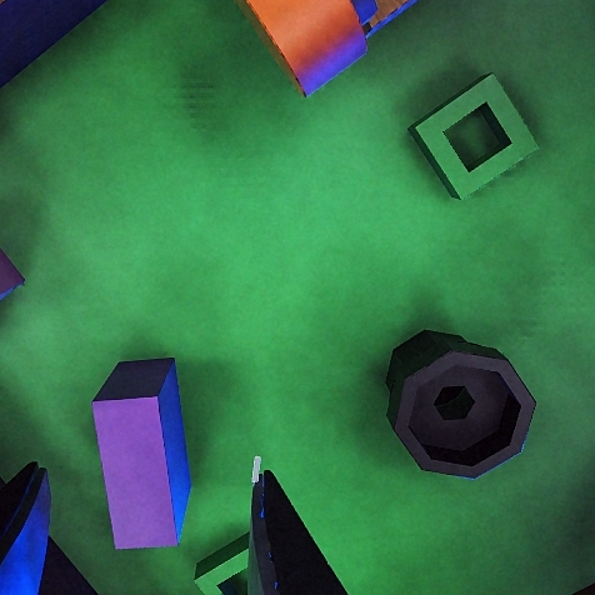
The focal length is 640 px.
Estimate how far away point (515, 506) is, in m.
0.17
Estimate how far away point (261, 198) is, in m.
0.16
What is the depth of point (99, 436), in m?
0.14
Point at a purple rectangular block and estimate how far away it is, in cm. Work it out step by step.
Pixel: (145, 433)
Edges: (130, 361), (154, 547)
Size in pixels = √((154 - 130)² + (547 - 361)²) = 188 px
Actual size ≈ 4.4 cm
Depth = focal length · actual size / size in pixels = 640 · 4.4 / 188 = 15.0 cm
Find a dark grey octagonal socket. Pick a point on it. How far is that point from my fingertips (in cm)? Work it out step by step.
Where the fingertips would meet: pixel (152, 490), depth ≈ 11.0 cm
Dark grey octagonal socket: pixel (503, 414), depth ≈ 14.4 cm
Ahead = object depth - fingertip depth = 14.4 - 11.0 = 3.4 cm
Right of the fingertips ≈ 7.5 cm
Down from the fingertips ≈ -0.7 cm
Distance = √(ahead² + right² + down²) = √(3.4² + 7.5² + (-0.7)²) = 8.3 cm
